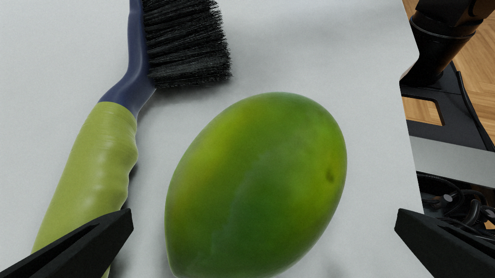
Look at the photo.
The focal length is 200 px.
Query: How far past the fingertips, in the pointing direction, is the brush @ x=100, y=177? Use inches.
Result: 1 inch.
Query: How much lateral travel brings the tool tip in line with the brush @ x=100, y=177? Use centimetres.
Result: It comes to 7 centimetres left.
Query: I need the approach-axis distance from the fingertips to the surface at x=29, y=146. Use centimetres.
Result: Estimated 7 centimetres.
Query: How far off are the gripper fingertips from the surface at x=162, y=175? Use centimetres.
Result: About 8 centimetres straight-line.
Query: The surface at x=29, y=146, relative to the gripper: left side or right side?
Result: That's left.
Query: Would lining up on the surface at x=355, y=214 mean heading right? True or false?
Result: True
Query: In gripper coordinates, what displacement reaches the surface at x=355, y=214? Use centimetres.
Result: Shift 5 centimetres right, 2 centimetres down and 4 centimetres forward.
